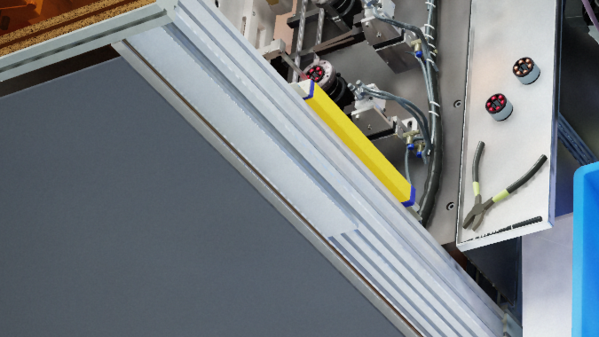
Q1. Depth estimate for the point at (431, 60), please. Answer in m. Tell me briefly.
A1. Roughly 3.50 m.

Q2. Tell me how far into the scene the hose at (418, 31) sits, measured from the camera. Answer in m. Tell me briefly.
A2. 3.47 m.

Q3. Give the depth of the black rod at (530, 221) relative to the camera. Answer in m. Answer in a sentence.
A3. The camera is 3.24 m from the black rod at (530, 221).

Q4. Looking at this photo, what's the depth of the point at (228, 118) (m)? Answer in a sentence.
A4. I'd estimate 2.95 m.

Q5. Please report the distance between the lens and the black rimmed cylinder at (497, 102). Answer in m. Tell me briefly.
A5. Maybe 3.41 m.

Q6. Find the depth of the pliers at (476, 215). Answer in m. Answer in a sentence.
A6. It's about 3.31 m away.

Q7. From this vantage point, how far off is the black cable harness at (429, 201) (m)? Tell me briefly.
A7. 3.35 m.

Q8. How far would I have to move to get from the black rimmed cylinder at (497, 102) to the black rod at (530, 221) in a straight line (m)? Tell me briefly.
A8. Approximately 0.24 m.

